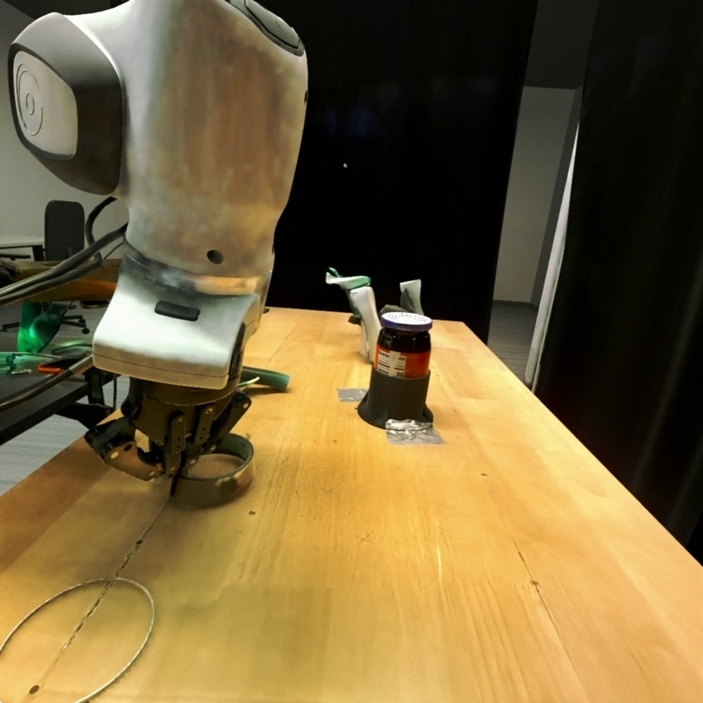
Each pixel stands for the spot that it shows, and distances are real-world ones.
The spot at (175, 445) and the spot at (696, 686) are 0.37 m apart.
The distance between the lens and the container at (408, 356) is 0.49 m.
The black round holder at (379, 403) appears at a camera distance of 0.51 m.
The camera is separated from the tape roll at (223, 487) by 0.35 m.
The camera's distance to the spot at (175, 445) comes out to 0.30 m.
